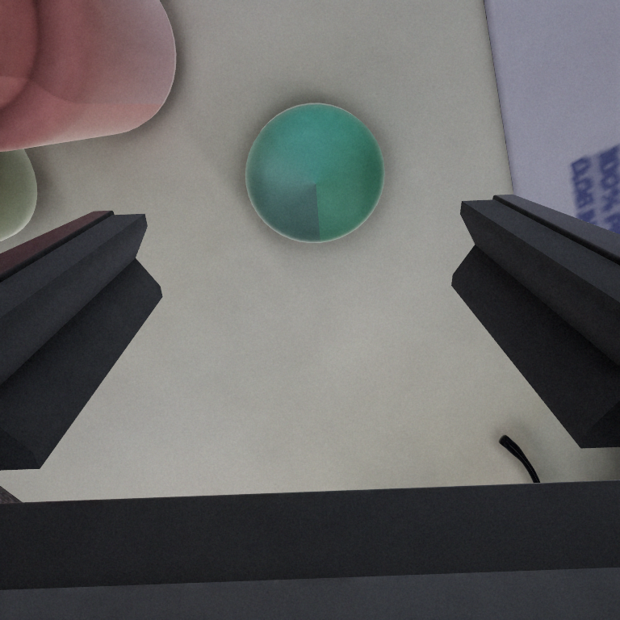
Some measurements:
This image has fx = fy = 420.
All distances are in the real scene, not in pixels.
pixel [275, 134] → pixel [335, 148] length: 3 centimetres
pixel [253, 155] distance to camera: 21 centimetres
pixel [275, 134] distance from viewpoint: 20 centimetres
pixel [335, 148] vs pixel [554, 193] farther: pixel [554, 193]
